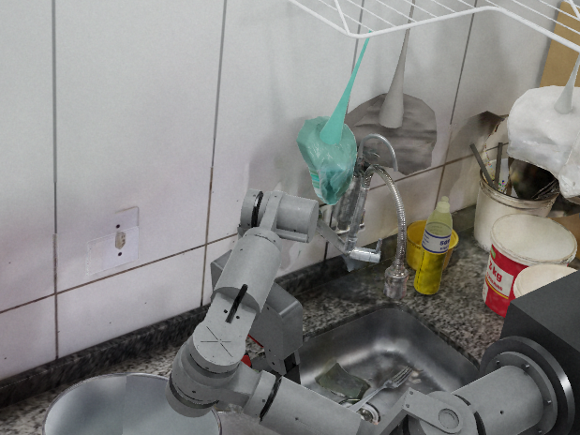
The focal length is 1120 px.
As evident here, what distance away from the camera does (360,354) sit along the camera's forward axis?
2.453m

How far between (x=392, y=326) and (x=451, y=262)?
23.6cm

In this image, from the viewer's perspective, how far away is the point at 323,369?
7.860ft

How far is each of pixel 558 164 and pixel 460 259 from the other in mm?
451

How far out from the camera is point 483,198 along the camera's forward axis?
258.6cm

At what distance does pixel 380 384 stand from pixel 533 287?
1.260ft

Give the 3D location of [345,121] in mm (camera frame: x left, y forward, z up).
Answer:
(-112, 2262, 194)

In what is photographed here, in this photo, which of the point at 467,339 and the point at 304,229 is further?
the point at 467,339

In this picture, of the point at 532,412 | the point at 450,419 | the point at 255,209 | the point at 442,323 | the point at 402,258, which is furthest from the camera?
the point at 442,323

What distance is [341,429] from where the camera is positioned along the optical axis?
1.517 meters

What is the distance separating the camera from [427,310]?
242.4 centimetres

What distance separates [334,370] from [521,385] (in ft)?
2.818

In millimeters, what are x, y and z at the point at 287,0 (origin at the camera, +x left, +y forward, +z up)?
(5, 2001, 387)

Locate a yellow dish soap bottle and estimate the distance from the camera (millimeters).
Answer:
(439,246), 2394 millimeters

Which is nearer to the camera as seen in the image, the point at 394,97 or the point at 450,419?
the point at 450,419

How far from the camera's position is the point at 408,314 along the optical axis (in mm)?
2438

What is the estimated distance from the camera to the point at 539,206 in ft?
8.328

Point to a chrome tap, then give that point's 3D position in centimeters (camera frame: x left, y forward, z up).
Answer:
(347,223), at (-11.6, 227.5, -1.2)

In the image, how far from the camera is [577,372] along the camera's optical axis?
1.586 meters
